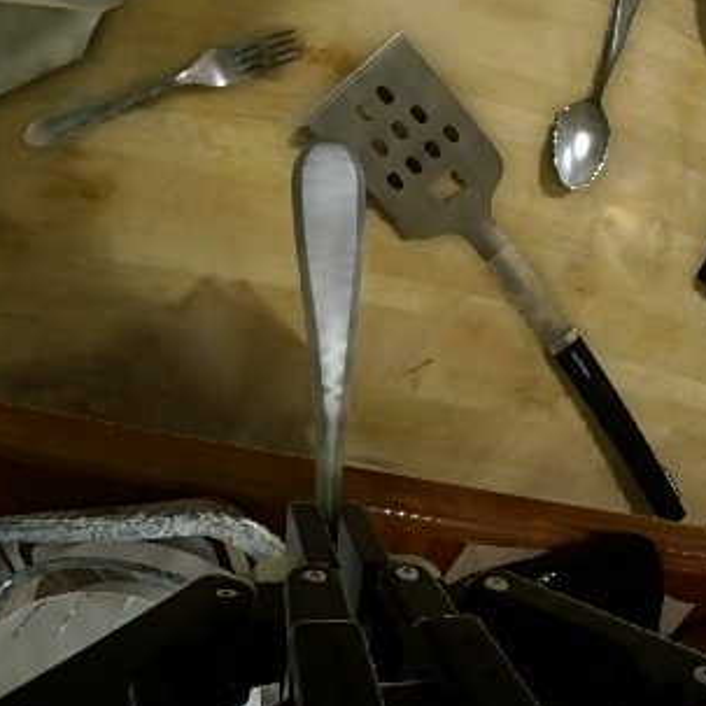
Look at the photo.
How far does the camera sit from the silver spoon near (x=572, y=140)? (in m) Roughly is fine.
The depth is 0.42 meters.
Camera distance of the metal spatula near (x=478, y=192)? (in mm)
Around 436 millimeters.
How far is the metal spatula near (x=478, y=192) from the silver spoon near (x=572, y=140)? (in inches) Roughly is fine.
That's roughly 3 inches.
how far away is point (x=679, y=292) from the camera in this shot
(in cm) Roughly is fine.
Depth: 48 centimeters.
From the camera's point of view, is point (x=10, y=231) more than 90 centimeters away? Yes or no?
no
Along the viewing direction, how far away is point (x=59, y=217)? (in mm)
Roughly 433 millimeters.
